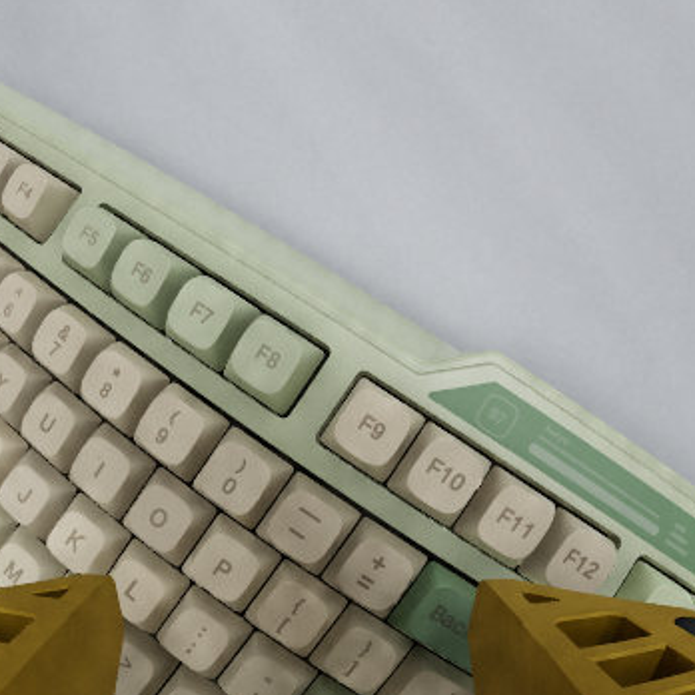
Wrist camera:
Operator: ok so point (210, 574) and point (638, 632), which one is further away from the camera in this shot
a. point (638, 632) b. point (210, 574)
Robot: b.
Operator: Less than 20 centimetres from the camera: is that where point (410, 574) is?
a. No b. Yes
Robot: b.
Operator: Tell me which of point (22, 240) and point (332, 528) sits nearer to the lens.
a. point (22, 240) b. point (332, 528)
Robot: b.
